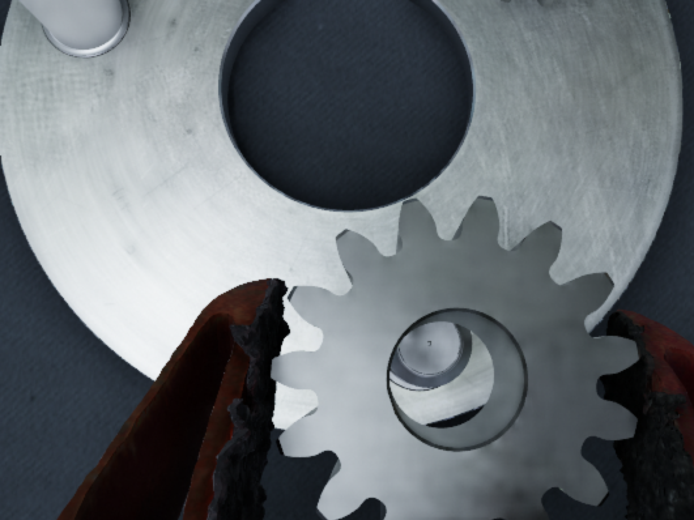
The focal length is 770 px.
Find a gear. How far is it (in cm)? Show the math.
Pixel: (532, 408)
Edge pixels: (273, 359), (640, 359)
Size in the image = 640 − 273 = 367 px
True size ≈ 4.1 cm
Distance from the camera = focal length × true size / size in the image = 770 × 4.1 / 367 = 8.6 cm
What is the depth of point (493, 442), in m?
0.09
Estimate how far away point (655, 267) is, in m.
0.16
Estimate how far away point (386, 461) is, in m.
0.08
